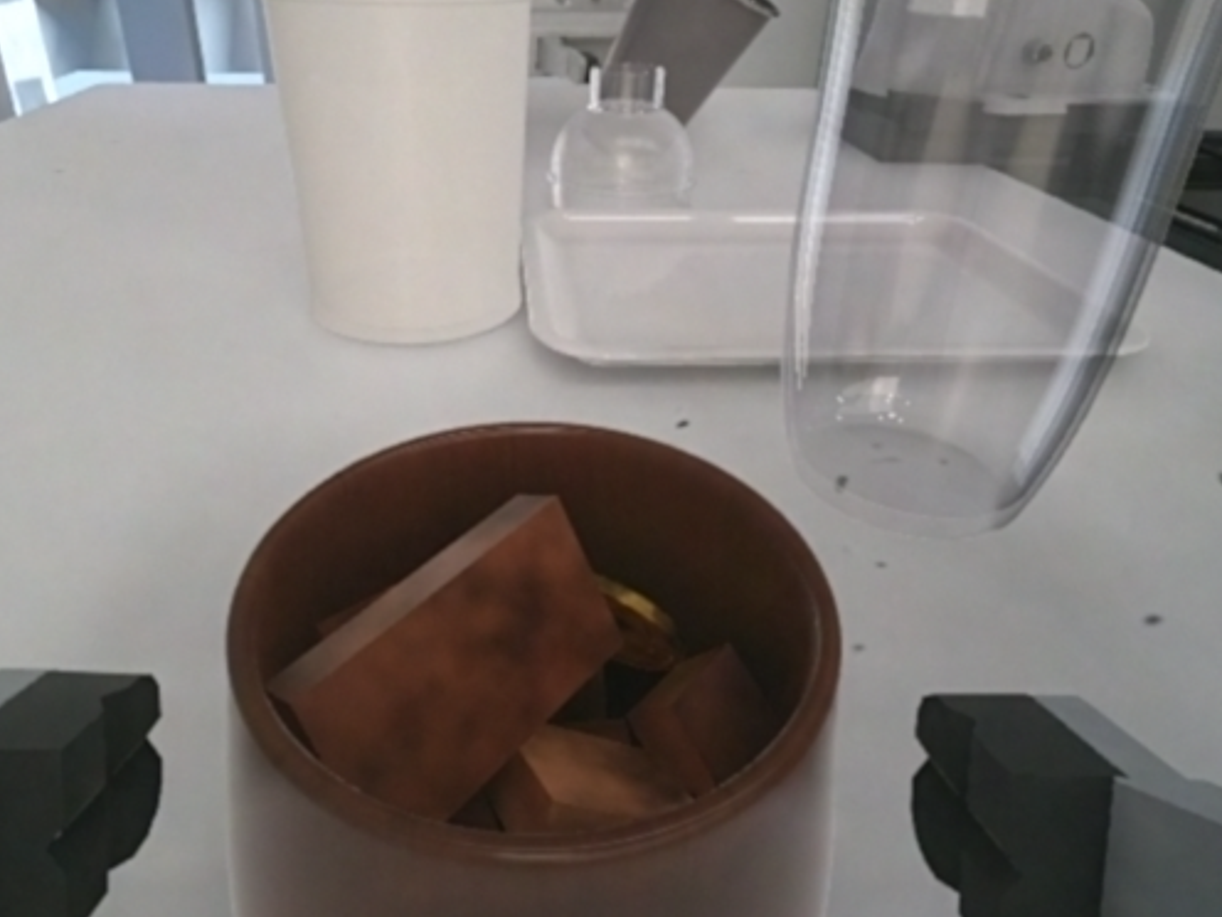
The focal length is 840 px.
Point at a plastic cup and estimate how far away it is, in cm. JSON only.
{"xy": [368, 23], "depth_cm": 26.8}
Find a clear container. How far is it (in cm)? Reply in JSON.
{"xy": [949, 193], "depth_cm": 17.8}
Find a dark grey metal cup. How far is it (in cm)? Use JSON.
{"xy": [705, 1], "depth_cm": 48.4}
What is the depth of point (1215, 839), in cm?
6.2
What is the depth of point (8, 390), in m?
0.288
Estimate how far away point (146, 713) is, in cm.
8.4
